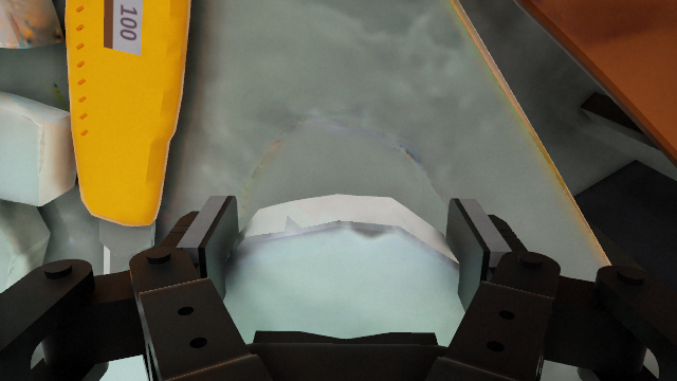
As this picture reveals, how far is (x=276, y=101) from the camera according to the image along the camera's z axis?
19.5 cm

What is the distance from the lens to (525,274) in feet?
0.341

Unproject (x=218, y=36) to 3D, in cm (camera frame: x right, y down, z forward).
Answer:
(-4.4, -5.6, 18.7)

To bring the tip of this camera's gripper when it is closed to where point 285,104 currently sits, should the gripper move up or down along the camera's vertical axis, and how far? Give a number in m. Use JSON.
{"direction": "up", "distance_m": 0.044}

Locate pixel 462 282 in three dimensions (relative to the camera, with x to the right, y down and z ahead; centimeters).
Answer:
(3.3, 2.4, 13.4)

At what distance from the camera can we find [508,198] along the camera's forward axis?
0.675ft

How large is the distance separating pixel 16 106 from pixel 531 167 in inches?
7.56

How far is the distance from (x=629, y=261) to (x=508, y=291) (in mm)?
806

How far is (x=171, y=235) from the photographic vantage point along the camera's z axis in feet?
0.430

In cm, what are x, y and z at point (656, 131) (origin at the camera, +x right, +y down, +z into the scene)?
(31.6, -5.8, 50.9)

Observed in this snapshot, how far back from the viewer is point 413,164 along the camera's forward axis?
20.2 cm

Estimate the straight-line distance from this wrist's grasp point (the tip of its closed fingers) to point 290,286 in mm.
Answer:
25

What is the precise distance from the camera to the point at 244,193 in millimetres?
207

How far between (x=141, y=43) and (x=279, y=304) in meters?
0.099

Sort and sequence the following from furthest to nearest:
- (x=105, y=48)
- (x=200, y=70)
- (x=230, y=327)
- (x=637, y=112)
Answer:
(x=637, y=112) > (x=200, y=70) > (x=105, y=48) > (x=230, y=327)

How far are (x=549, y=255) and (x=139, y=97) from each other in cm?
17.2

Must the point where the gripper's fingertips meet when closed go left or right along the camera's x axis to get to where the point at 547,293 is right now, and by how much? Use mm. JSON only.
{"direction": "right", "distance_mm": 38}

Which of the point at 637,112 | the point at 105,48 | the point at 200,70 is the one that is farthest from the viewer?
the point at 637,112

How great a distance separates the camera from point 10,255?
19.1 cm

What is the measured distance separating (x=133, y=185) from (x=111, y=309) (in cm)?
9.3

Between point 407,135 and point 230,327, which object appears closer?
point 230,327

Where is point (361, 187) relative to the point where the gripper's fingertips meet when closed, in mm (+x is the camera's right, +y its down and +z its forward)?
(8, -12, 53)

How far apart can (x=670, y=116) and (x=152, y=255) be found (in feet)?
1.788

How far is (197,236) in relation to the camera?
4.77 inches

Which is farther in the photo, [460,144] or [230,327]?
[460,144]

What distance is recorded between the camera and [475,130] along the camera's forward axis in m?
0.197

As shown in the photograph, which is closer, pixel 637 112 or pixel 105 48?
pixel 105 48
